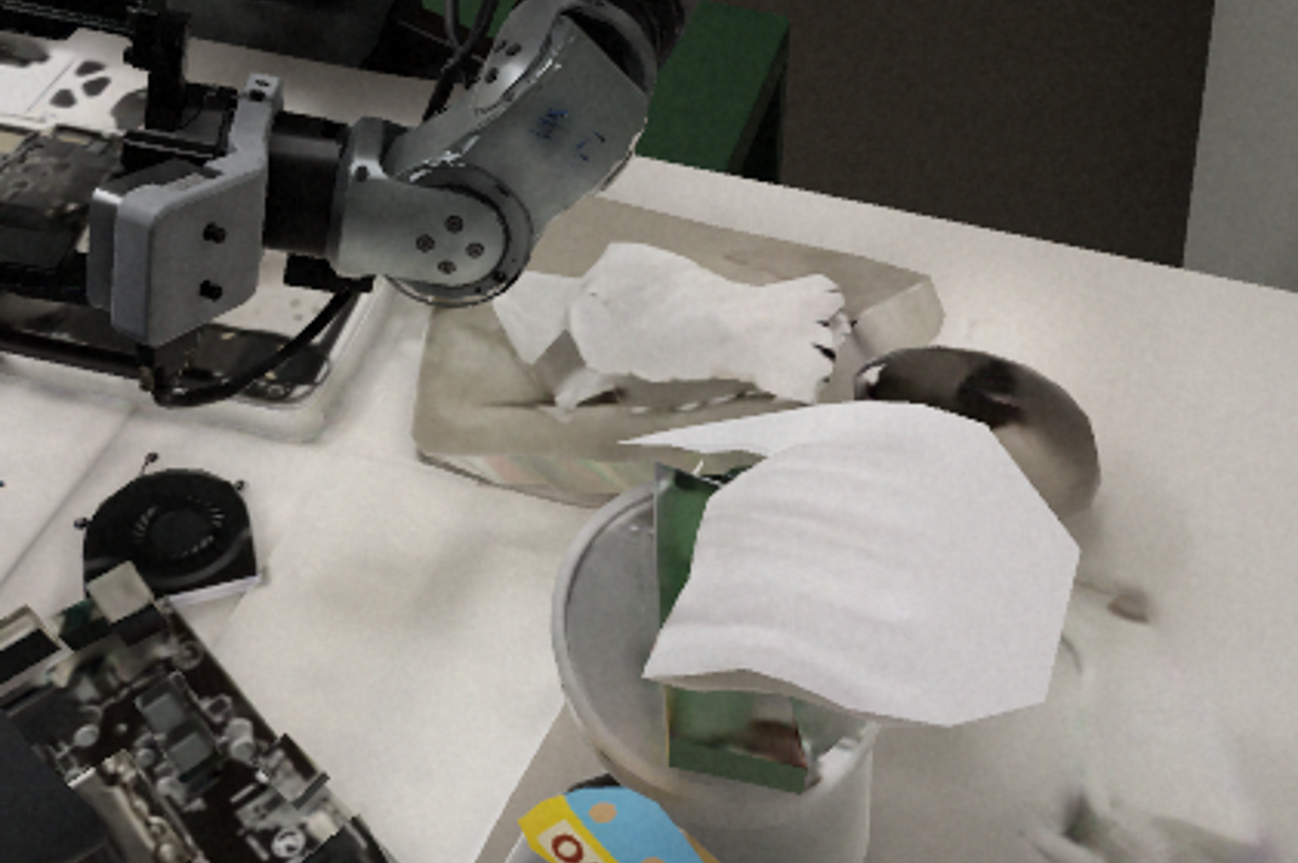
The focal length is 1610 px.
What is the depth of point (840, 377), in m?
0.691
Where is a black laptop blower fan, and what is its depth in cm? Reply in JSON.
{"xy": [168, 540], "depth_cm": 65.5}
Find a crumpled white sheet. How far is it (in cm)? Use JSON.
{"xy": [781, 334], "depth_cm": 67.5}
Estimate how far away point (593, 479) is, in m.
0.685
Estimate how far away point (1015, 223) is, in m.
1.921
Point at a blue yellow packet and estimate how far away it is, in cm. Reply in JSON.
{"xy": [568, 833], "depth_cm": 44.8}
